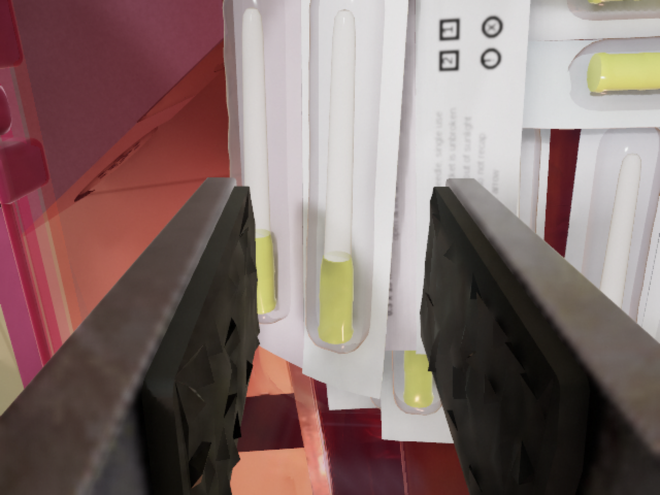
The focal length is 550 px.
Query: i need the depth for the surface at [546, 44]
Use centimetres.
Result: 11 centimetres.
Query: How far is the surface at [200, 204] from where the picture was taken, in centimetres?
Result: 6 centimetres.
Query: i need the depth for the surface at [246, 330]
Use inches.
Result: 3 inches.
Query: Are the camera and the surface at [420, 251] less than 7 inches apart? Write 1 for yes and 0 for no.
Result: 1
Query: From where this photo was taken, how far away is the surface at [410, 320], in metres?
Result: 0.12 metres.
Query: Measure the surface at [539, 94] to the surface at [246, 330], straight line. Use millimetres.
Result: 73 millimetres.
